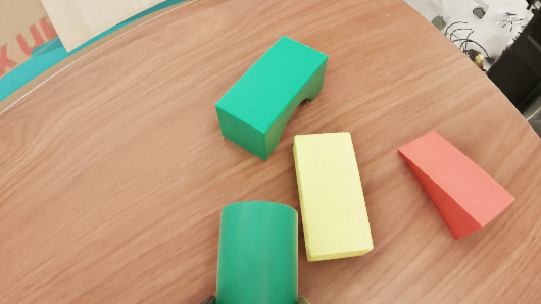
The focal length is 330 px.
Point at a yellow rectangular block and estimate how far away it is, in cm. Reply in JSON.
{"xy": [326, 192], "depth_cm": 14.8}
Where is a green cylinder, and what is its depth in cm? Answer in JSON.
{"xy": [249, 234], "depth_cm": 10.8}
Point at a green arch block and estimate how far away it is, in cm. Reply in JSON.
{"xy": [264, 101], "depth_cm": 14.9}
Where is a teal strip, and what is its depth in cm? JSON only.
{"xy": [30, 66], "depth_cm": 21.9}
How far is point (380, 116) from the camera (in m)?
0.182
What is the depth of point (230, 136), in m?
0.169
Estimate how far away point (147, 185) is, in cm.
16.5
